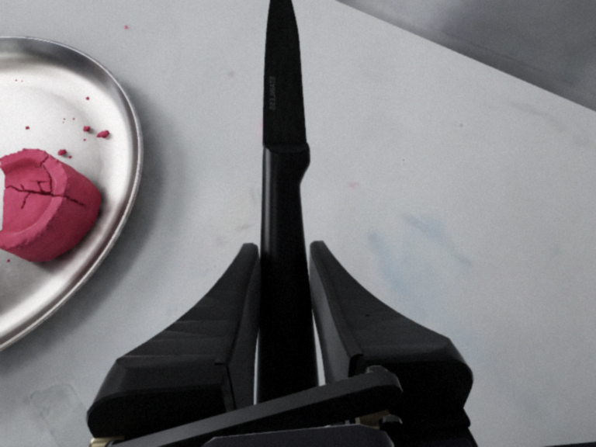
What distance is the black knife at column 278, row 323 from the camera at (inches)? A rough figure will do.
4in.

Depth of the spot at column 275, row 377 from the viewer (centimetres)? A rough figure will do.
Depth: 11cm.

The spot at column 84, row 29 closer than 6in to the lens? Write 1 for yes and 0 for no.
0

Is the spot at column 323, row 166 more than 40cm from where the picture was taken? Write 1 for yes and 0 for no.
0

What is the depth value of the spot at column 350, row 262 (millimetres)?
208mm, roughly.

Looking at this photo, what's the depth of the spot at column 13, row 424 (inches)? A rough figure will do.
7in or so.

